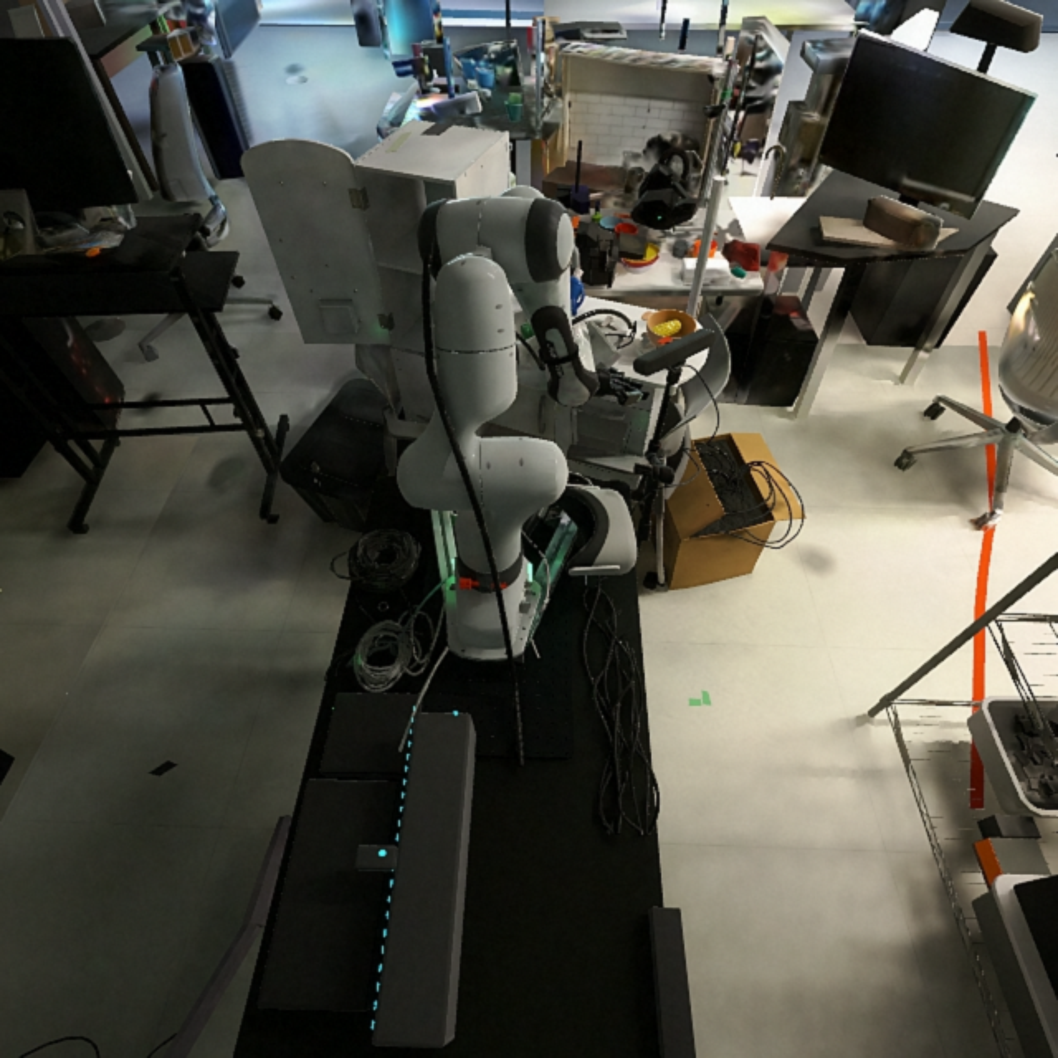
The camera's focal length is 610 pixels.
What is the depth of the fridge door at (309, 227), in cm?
147.6
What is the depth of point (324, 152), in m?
1.331
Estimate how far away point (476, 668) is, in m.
1.144
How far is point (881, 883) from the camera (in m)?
1.595
